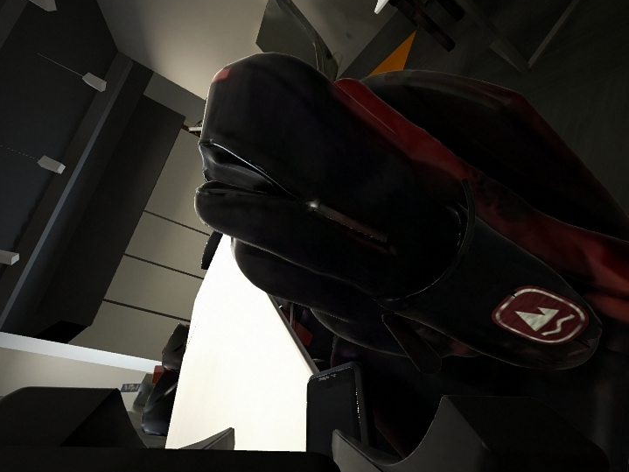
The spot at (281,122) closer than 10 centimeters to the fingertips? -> no
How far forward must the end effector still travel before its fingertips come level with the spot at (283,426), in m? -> roughly 0.126 meters
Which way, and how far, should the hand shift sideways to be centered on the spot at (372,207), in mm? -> 77 millimeters right
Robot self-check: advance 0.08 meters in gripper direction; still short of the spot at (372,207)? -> yes
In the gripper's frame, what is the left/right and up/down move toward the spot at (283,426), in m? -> 0.006 meters left, 0.141 meters down
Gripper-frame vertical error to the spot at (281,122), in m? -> 0.179 meters up
